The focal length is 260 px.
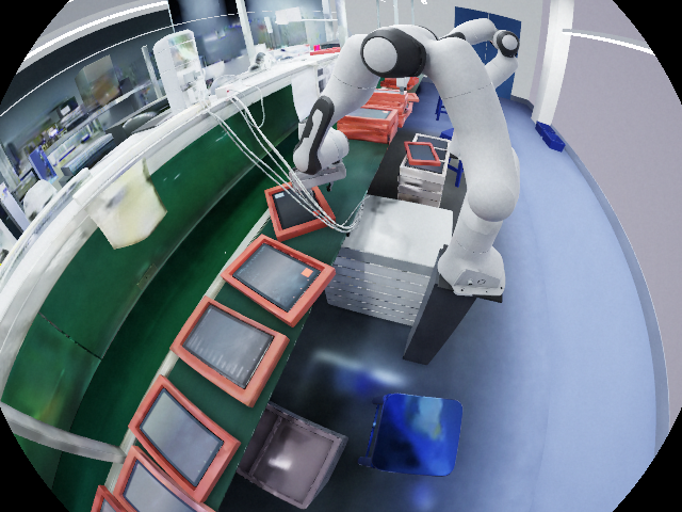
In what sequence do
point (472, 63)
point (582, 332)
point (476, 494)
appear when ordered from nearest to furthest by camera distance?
point (472, 63)
point (476, 494)
point (582, 332)

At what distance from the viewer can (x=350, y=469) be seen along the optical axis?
91.2cm

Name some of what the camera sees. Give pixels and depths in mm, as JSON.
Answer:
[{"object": "red case", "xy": [280, 233], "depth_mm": 838}, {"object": "blue plastic stool", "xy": [431, 448], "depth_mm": 630}]

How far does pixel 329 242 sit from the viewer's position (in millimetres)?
832

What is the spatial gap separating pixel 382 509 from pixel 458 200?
89.38 inches

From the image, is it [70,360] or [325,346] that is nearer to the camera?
[70,360]

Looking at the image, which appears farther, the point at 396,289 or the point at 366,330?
the point at 366,330

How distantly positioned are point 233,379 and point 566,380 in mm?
1740

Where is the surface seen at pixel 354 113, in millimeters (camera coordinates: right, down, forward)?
(72, -774, 1252)

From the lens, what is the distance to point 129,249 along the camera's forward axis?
696mm

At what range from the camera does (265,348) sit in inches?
23.44

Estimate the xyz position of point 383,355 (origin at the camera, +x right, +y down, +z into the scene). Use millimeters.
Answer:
(224, 531, 1287)

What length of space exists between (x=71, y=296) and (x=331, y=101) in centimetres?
96.7

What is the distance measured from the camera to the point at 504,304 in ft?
4.567

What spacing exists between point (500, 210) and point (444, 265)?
31.5 cm

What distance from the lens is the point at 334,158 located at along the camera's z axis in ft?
2.330

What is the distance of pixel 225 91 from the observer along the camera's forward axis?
0.638m

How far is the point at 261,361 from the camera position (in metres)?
0.564
